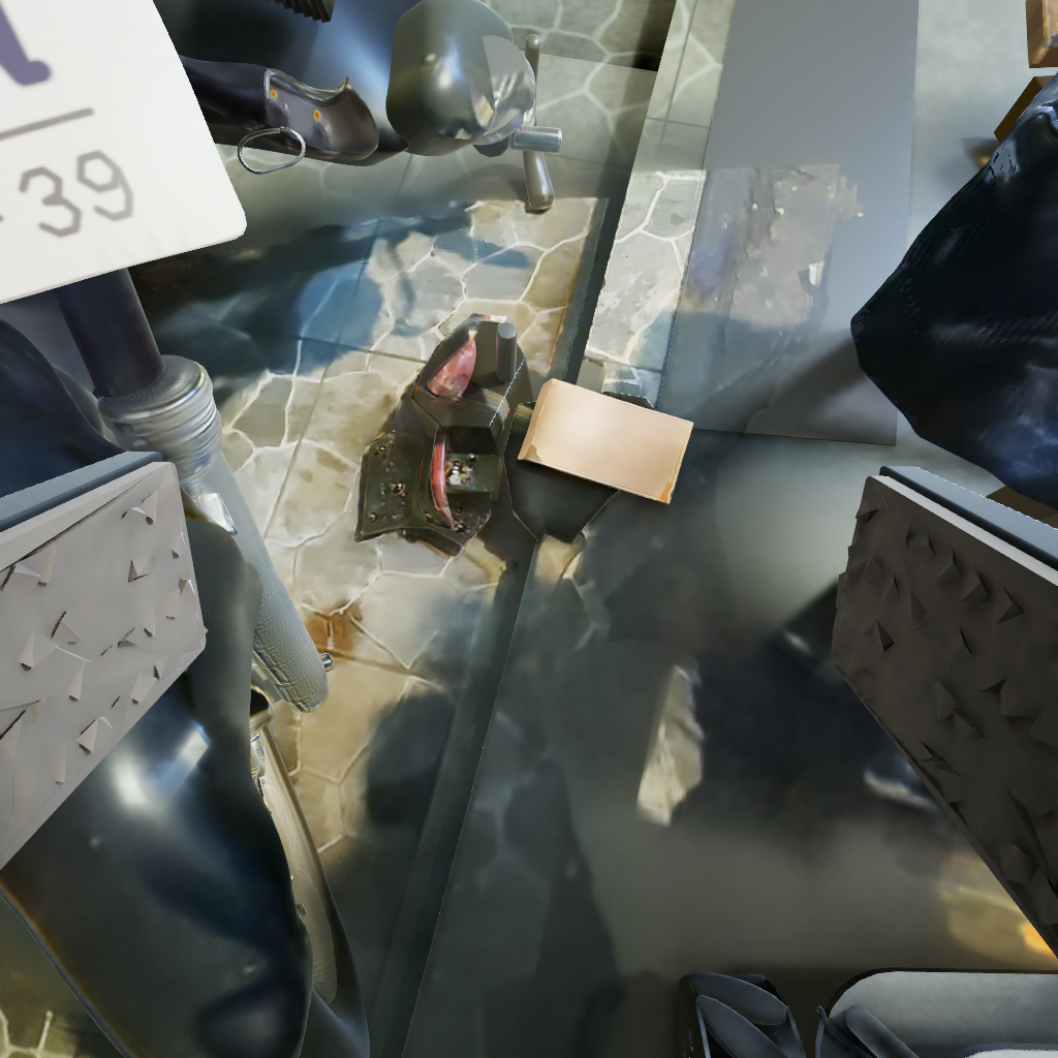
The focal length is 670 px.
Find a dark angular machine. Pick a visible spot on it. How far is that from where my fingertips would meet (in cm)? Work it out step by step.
Where the fingertips would meet: pixel (517, 564), depth ≈ 8.1 cm
Dark angular machine: pixel (466, 398), depth ≈ 84.2 cm
Forward = object depth − fingertip depth = 84.2 − 8.1 = 76.1 cm
Right of the fingertips ≈ -7.8 cm
Down from the fingertips ≈ -16.9 cm
Straight-line distance = √(forward² + right² + down²) = √(76.1² + (-7.8)² + (-16.9)²) = 78.3 cm
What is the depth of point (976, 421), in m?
0.383
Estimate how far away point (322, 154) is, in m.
0.588
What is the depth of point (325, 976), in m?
0.536
